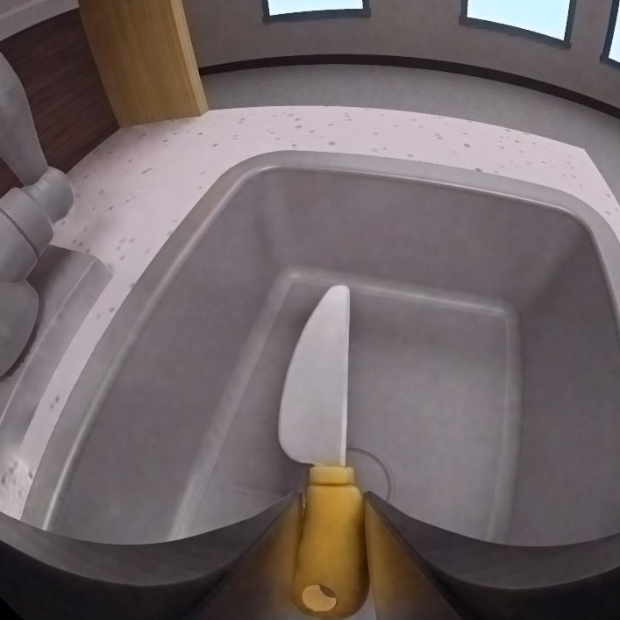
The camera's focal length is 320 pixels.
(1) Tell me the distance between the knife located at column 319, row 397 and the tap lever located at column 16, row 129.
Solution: Approximately 0.147 m
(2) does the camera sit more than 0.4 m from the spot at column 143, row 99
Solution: No
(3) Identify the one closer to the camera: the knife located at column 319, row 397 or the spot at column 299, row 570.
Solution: The spot at column 299, row 570
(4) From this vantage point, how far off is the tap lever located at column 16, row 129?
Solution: Approximately 0.063 m
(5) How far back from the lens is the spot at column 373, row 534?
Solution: Approximately 0.069 m
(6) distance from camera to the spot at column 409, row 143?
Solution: Approximately 0.143 m
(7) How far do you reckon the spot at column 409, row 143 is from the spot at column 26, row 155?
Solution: Approximately 0.173 m
